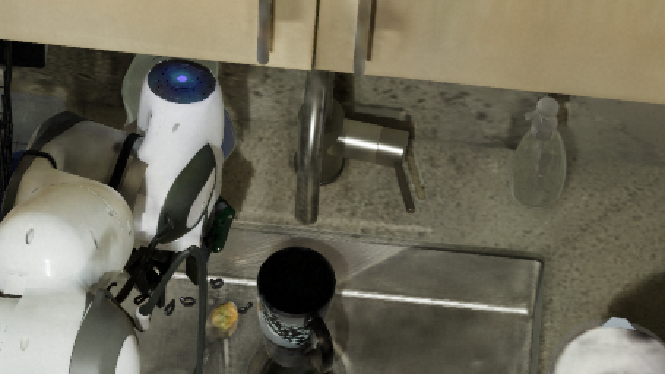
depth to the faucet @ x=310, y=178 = 3.6m
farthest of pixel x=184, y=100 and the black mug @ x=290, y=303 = The black mug @ x=290, y=303
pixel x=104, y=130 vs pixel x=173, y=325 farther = Pixel x=173, y=325
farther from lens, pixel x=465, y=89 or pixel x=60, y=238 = Pixel x=465, y=89
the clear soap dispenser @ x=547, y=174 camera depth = 3.9m
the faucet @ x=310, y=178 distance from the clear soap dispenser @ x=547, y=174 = 0.4m
